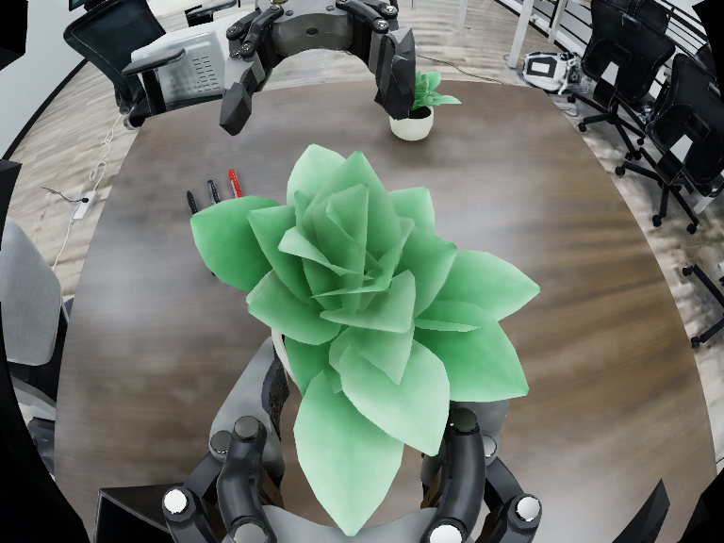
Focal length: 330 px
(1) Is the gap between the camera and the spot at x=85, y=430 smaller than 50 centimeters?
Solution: Yes.
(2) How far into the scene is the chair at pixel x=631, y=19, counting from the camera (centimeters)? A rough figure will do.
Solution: 91 centimeters.
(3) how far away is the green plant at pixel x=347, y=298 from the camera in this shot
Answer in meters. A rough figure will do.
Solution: 0.08 meters.
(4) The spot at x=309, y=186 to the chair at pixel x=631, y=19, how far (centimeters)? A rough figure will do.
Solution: 198 centimeters.
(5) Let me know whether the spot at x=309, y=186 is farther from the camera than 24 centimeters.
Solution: No.
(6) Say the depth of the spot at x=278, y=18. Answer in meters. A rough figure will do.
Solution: 0.16 meters.
